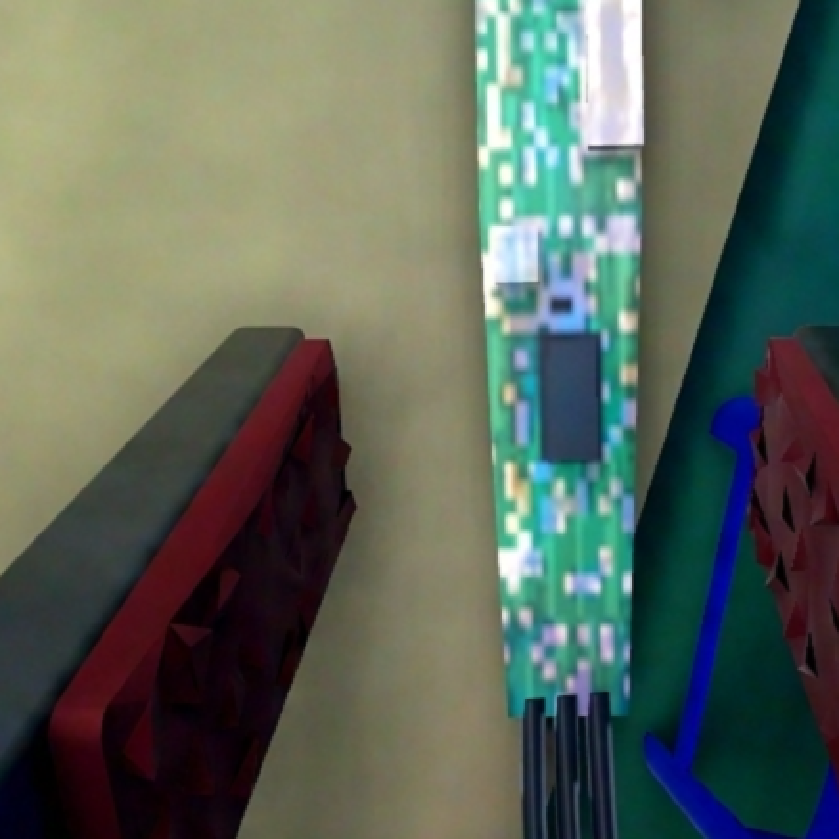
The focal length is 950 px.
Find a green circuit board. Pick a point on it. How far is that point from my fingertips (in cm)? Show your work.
Where the fingertips would meet: at (549, 433), depth ≈ 7.5 cm
Green circuit board: at (556, 613), depth ≈ 8.8 cm
Ahead = object depth - fingertip depth = 8.8 - 7.5 = 1.3 cm
Right of the fingertips ≈ 0.1 cm
Down from the fingertips ≈ 1.8 cm
Total distance = √(ahead² + right² + down²) = √(1.3² + 0.1² + 1.8²) = 2.2 cm
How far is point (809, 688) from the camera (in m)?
0.06
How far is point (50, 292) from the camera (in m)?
0.09
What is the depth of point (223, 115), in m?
0.09
